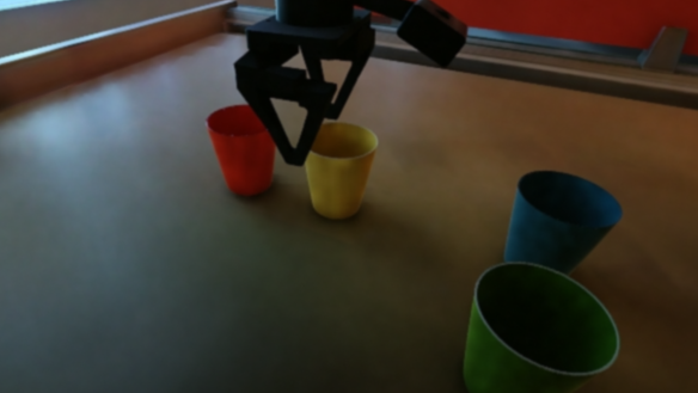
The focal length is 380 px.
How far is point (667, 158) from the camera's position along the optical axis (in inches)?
22.53

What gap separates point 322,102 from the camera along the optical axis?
0.805 feet

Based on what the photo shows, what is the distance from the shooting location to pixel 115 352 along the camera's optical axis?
0.281 meters

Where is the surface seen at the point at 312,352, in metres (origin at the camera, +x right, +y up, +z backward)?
(-0.029, -0.119, -0.294)

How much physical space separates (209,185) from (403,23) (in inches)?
12.03

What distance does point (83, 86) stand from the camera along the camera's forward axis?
2.197 feet

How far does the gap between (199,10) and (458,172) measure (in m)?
0.769

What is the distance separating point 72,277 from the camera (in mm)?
333

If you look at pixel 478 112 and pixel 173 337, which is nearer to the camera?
pixel 173 337

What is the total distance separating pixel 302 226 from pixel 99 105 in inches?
17.95

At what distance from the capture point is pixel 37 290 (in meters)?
0.319

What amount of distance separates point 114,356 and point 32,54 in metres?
0.593

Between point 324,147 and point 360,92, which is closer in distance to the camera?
point 324,147

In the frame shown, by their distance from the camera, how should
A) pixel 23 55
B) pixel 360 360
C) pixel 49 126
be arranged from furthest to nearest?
pixel 23 55 → pixel 49 126 → pixel 360 360

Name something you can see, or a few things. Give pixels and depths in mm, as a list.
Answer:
- yellow plastic cup [346,165]: 363 mm
- green plastic cup [546,326]: 278 mm
- red plastic cup [251,151]: 397 mm

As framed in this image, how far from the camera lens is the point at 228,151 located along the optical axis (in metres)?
0.395

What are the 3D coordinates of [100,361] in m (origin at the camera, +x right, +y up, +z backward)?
(-0.183, -0.121, -0.275)

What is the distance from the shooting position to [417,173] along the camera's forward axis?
0.502 metres
